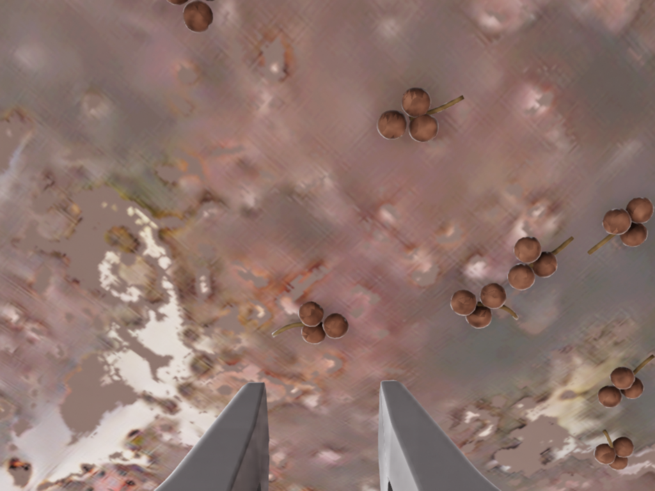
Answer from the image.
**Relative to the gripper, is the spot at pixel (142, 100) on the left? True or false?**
true

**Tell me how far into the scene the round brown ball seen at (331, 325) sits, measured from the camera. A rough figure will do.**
13 centimeters

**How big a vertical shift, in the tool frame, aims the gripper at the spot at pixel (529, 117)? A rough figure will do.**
4 centimeters up

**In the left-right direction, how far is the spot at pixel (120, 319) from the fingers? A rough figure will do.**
4 centimeters left

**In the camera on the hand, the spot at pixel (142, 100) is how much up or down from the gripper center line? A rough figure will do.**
4 centimeters up

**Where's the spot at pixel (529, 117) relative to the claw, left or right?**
right

